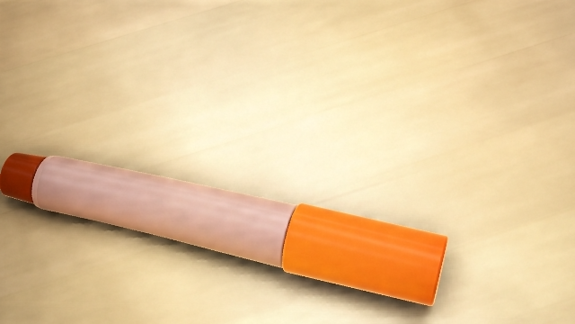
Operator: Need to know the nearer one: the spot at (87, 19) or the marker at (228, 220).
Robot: Between the spot at (87, 19) and the marker at (228, 220), the one more in the foreground is the marker at (228, 220).
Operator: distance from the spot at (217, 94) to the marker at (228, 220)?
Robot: From the spot at (217, 94) to the marker at (228, 220) it is 5.4 centimeters.
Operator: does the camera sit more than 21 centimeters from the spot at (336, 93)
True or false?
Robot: true
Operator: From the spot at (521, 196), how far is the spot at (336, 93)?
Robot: The distance separating the spot at (521, 196) and the spot at (336, 93) is roughly 6.3 centimeters.
